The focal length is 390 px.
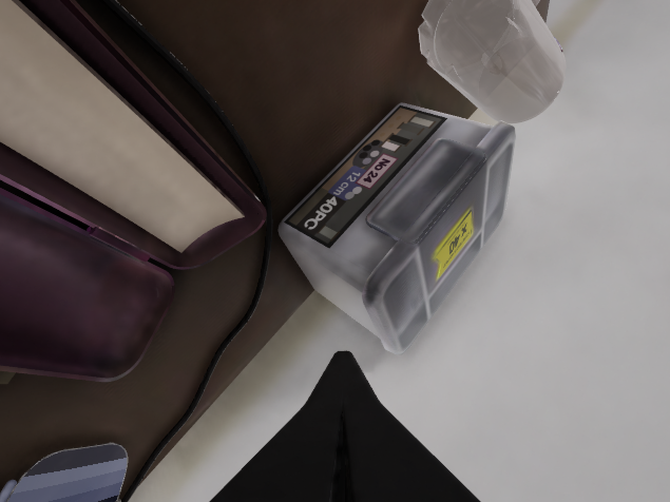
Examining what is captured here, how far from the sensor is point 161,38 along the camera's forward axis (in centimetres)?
14.7

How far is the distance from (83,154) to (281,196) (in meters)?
0.107

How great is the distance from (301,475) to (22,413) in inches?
6.94

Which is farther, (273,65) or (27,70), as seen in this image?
(273,65)

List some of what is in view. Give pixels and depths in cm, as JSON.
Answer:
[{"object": "black charging cable", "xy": [134, 25], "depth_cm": 13.6}, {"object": "clear cylindrical cup", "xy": [501, 46], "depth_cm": 21.3}, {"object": "plastic box", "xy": [401, 264], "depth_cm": 18.8}]

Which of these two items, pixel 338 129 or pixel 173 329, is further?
pixel 338 129

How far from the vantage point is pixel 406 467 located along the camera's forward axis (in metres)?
0.056

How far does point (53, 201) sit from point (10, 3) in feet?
0.180

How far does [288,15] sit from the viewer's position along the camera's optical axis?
179 mm

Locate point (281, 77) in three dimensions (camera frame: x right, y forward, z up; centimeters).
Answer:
(-2.6, 19.1, 8.4)

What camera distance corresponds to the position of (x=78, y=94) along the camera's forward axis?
0.384 feet

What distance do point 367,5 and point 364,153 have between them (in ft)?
0.260

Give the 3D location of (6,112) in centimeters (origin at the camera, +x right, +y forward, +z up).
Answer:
(-9.0, 11.4, 3.8)

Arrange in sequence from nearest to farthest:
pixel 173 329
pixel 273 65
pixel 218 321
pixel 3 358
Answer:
1. pixel 3 358
2. pixel 273 65
3. pixel 173 329
4. pixel 218 321

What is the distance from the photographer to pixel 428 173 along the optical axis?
0.213m

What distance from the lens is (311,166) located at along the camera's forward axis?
23.4cm

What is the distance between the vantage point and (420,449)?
6.0 cm

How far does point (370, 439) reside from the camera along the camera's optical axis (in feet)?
0.210
